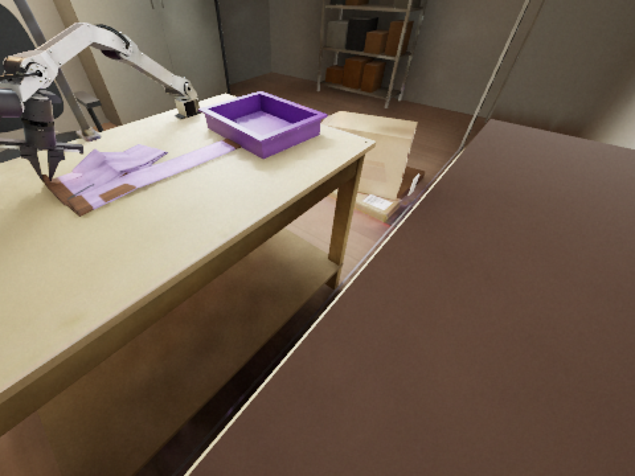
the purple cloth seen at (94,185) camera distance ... 25.3 inches
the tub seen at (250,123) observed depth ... 38.5 inches
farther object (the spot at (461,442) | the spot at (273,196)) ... the spot at (461,442)
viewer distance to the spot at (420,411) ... 42.3 inches
